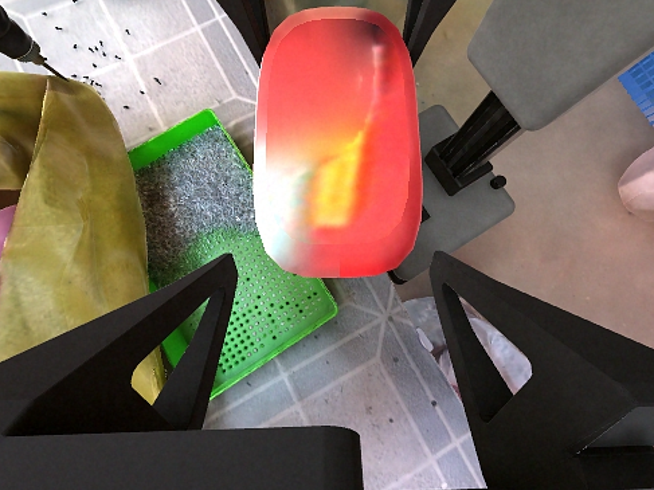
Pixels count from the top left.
Operator question: is the point at <28, 273> to the gripper's left in this view? yes
Operator question: is the point at <419, 345> to the gripper's left in this view? no
Along the viewing direction, how far away is the red rounded block seen at <329, 133>? approximately 131 millimeters
What is the depth gap between the gripper fingertips and the point at <419, 345>, along the approach direction only? approximately 56 millimeters
Estimate the camera's range to the point at <28, 273>. approximately 188 millimeters
